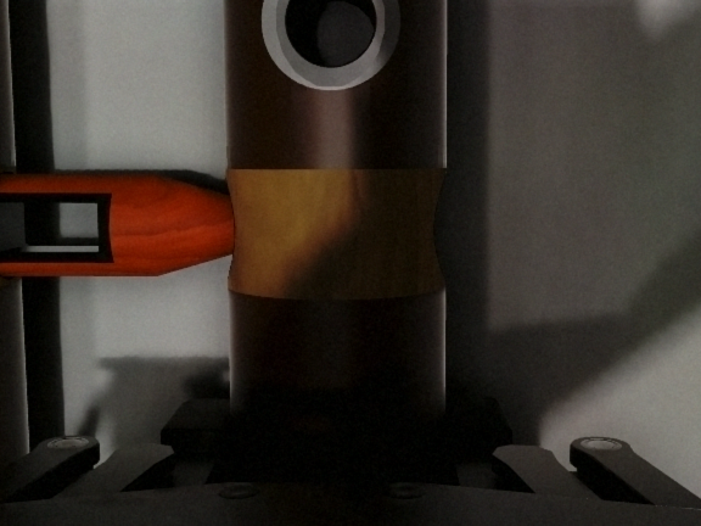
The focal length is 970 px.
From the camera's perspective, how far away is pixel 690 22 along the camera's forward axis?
0.14 meters

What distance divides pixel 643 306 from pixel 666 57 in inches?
1.47

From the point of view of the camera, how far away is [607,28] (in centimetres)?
14.4

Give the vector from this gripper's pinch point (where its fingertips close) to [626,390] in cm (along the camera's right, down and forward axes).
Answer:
(4.4, -0.9, 0.4)

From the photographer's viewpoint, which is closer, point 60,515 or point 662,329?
point 60,515

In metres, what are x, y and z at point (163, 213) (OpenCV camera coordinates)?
(-0.024, -0.006, 0.128)

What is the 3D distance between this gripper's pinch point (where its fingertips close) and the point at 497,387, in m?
0.03

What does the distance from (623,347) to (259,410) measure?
5.9 cm

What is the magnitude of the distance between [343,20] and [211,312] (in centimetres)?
4.8

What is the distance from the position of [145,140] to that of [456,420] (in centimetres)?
6.2

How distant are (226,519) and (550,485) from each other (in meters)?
0.04

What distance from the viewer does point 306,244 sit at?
0.12m

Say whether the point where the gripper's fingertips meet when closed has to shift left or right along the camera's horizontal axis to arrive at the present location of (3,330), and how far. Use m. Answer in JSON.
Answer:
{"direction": "left", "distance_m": 0.046}

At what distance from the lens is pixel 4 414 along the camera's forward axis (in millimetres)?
134

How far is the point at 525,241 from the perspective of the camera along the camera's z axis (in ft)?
0.48

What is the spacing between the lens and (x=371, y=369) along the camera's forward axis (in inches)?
4.80

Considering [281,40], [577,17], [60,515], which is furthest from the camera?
[577,17]

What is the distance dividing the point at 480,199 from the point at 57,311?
0.219 feet

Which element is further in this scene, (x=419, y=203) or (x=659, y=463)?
(x=659, y=463)

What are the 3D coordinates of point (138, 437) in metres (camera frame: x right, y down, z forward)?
(-0.033, 0.027, 0.152)

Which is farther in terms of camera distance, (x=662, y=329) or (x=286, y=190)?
(x=662, y=329)

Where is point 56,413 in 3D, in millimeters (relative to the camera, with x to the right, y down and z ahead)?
(-45, 23, 152)

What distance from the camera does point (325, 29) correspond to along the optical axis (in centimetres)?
13.8

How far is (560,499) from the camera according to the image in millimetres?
91

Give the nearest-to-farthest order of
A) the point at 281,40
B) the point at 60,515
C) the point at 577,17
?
the point at 60,515, the point at 281,40, the point at 577,17

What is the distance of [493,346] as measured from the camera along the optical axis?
0.15 m
